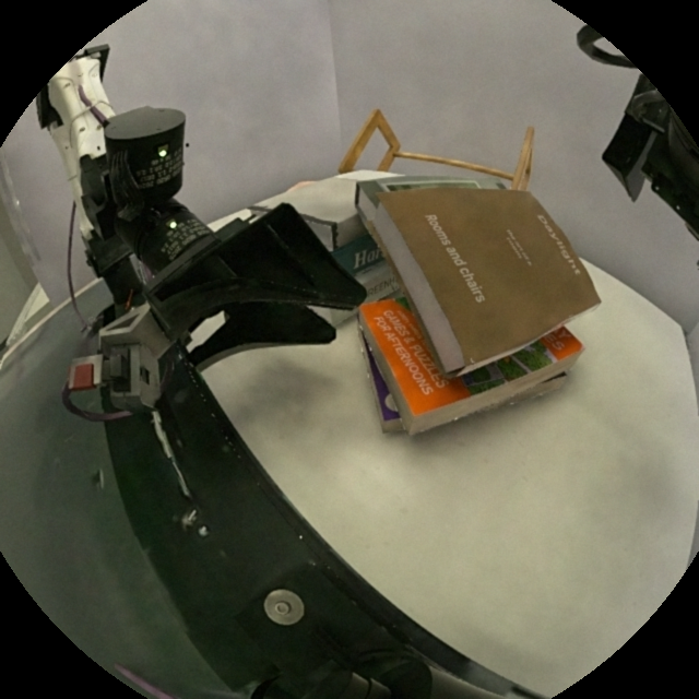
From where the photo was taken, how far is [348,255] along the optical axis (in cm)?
30.0

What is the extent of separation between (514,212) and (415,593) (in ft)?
1.09

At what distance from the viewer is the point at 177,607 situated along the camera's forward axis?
0.11 metres

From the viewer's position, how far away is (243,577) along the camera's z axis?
138mm

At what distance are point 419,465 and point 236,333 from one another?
179 millimetres

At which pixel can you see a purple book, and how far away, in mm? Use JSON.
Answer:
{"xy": [391, 417], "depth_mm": 208}

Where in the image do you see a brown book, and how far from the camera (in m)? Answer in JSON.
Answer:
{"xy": [492, 249], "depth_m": 0.192}

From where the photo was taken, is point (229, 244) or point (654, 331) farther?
point (654, 331)

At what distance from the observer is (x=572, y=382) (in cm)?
23.9

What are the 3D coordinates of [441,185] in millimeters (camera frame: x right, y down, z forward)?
(108, -193, 274)

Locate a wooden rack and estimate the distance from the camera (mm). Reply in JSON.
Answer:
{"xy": [521, 168], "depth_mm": 319}

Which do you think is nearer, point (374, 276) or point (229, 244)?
point (229, 244)

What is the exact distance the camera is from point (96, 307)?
0.40m

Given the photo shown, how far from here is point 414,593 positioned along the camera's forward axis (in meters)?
0.13

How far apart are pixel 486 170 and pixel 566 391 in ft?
1.62

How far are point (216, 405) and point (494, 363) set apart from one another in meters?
0.25

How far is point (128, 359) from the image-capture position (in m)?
0.13

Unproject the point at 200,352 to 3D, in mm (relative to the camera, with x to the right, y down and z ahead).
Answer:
(-116, 2, 196)

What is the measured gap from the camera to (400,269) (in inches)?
8.31

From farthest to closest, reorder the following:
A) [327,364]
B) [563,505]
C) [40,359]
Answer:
[40,359], [327,364], [563,505]
